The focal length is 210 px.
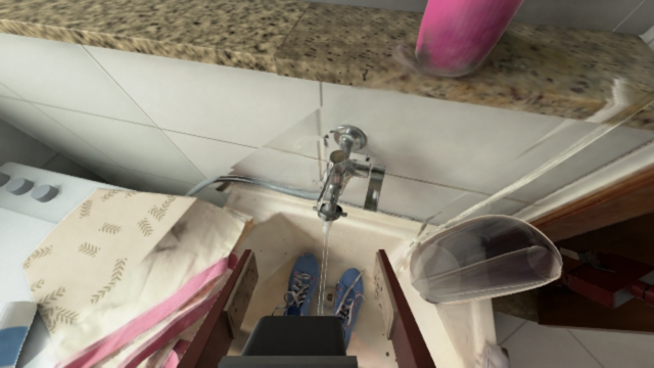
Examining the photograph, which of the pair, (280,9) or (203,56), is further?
(280,9)

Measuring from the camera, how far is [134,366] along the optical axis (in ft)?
1.079

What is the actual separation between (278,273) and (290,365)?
2.273 ft

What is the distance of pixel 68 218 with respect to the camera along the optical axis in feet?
1.594

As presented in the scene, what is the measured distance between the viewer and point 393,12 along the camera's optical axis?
0.880ft

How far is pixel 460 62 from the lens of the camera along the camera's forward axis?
0.593 feet

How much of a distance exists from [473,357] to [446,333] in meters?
0.049

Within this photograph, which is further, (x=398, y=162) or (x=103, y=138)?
(x=103, y=138)

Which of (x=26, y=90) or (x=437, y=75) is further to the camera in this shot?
(x=26, y=90)

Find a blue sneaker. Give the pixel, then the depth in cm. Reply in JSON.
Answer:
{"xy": [307, 285], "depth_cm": 59.0}

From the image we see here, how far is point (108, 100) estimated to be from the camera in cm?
38.9

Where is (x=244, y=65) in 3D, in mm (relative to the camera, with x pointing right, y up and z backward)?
(-92, 132, -237)

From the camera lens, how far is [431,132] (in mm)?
268

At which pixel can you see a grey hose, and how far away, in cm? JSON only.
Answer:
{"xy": [208, 182], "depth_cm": 52.2}

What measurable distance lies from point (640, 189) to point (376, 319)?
1.873 ft

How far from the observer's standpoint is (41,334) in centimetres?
38.0

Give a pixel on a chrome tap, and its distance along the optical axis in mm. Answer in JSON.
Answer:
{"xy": [347, 144], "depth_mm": 295}

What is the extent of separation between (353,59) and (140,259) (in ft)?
1.801

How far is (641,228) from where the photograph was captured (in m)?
0.744

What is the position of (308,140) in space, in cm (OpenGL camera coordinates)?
(-3.0, 7.0, -34.1)

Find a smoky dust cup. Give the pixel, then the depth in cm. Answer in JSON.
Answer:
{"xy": [491, 265], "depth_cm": 22.3}
